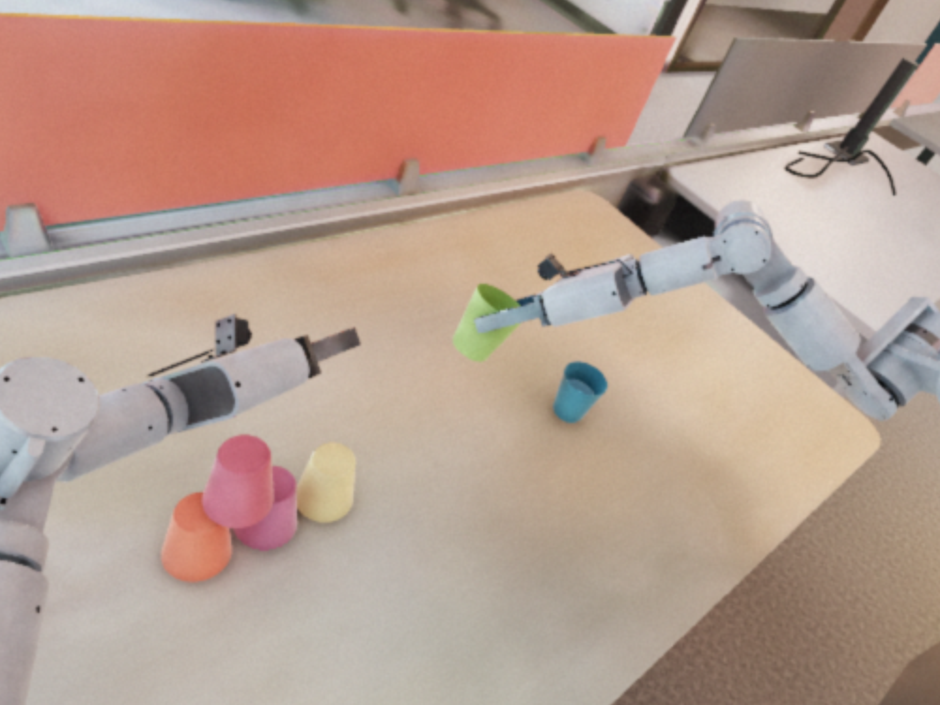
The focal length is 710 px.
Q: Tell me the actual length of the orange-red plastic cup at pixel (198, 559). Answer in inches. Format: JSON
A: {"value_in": 4.0}
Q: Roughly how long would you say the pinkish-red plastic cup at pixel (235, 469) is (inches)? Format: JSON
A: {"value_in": 4.0}
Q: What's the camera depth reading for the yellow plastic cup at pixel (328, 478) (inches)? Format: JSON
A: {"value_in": 33.8}
